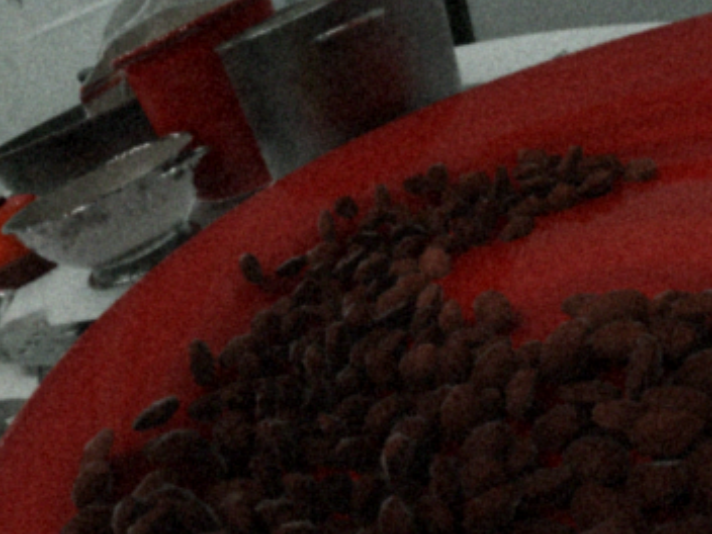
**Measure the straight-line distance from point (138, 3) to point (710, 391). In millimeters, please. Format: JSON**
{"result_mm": 448}

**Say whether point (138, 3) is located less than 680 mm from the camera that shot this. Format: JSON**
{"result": true}

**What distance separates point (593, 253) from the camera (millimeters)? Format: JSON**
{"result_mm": 146}

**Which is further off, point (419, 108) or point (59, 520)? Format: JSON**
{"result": "point (419, 108)"}

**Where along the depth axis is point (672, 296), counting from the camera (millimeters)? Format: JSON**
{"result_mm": 108}

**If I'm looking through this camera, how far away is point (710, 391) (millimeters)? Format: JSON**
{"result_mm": 92}

